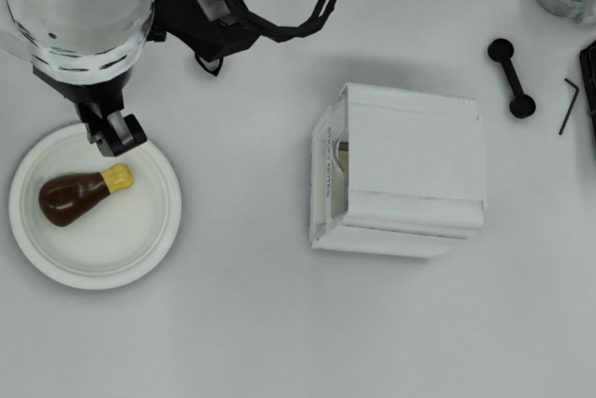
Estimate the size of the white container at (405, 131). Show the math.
True size ≈ 15.1 cm
Edges: (311, 164), (485, 177)
Apparent size = √((485 - 311)² + (177 - 164)²) = 174 px
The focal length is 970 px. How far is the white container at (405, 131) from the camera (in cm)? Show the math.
Depth = focal length · true size / apparent size = 970 · 15.1 / 174 = 84.2 cm
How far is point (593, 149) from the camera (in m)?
0.977
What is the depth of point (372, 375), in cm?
87.3
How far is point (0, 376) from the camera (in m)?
0.819
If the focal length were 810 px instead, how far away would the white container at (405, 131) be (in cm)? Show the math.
Depth = focal length · true size / apparent size = 810 · 15.1 / 174 = 70.3 cm
